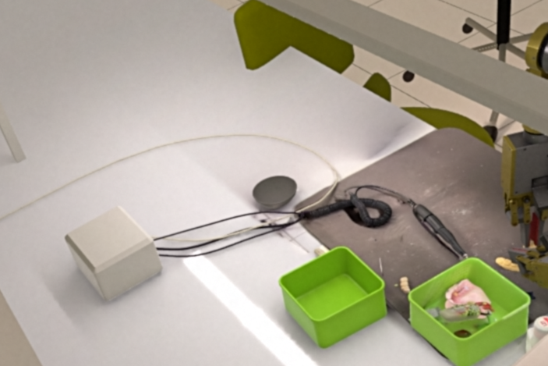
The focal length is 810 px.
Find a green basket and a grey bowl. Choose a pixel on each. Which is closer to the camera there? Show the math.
Green basket: pixel (338, 285), depth ≈ 141.1 cm
Grey bowl: pixel (272, 192), depth ≈ 164.0 cm
Comparison: 141.1 < 164.0
Answer: green basket
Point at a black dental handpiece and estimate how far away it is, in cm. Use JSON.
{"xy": [424, 215], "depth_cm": 144.3}
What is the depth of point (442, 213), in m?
1.476
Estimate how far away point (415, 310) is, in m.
1.260
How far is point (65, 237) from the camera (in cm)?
157.4
